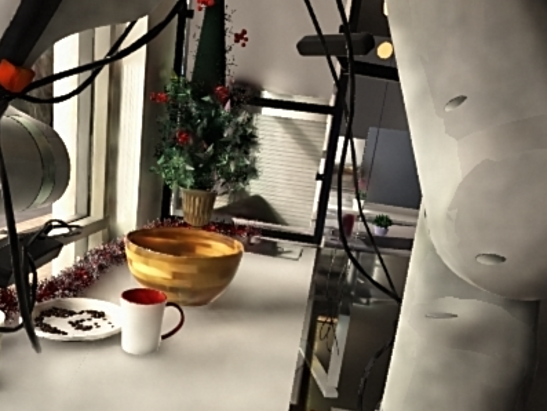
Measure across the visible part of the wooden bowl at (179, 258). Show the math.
Actual span ≈ 26.2 cm
Edges: (129, 266), (238, 266)
Span in pixels = 238 - 129 = 109 px
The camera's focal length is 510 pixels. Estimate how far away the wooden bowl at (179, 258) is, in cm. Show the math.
Depth = focal length * actual span / span in pixels = 510 * 26.2 / 109 = 122.6 cm
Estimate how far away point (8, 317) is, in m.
1.066
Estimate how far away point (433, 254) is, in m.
0.428
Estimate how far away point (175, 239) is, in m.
1.424
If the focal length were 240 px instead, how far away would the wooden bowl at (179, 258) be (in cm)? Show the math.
Depth = focal length * actual span / span in pixels = 240 * 26.2 / 109 = 57.7 cm
